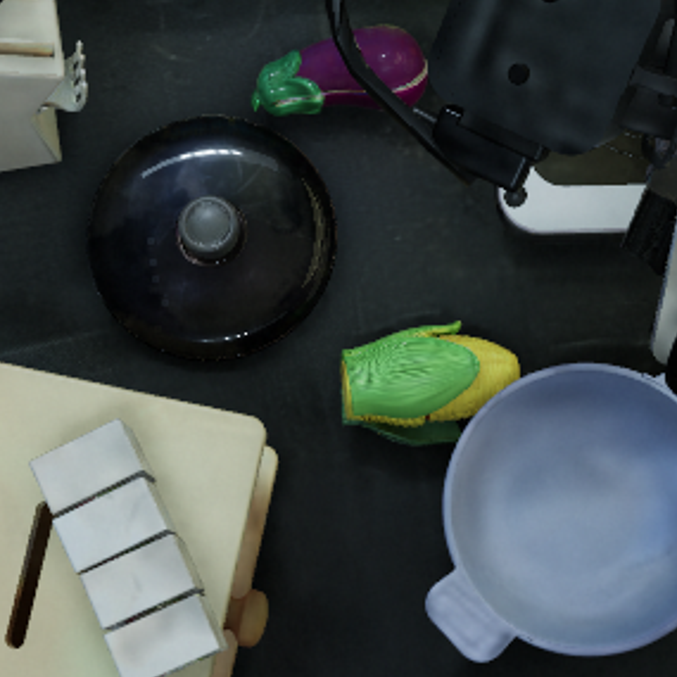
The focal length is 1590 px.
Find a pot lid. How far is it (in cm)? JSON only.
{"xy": [214, 257], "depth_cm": 71.5}
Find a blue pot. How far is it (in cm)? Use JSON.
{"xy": [606, 528], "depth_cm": 70.5}
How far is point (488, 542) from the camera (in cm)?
70.0
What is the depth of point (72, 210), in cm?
73.9
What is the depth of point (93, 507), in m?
0.569
